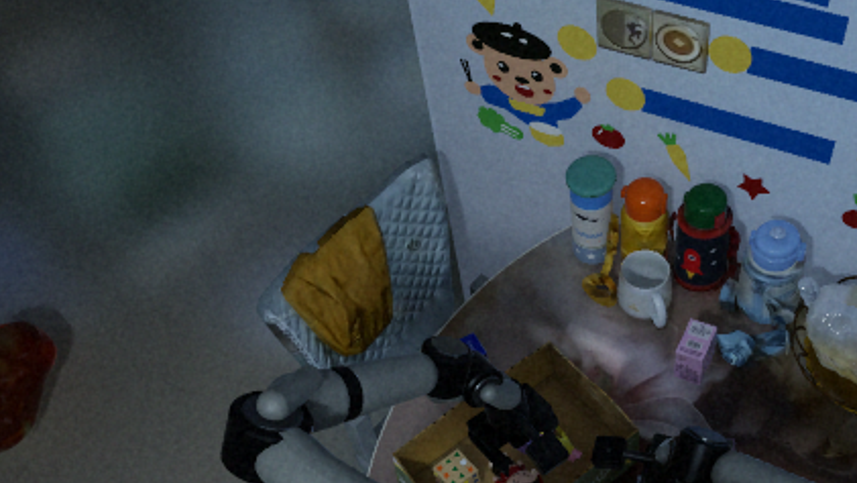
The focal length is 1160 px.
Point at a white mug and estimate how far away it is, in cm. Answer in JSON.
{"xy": [644, 294], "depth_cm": 183.2}
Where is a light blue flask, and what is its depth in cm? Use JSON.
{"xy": [758, 296], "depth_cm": 180.9}
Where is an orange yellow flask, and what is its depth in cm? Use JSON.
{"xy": [630, 243], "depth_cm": 189.4}
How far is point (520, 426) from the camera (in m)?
1.500
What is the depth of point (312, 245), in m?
1.886
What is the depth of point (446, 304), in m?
2.101
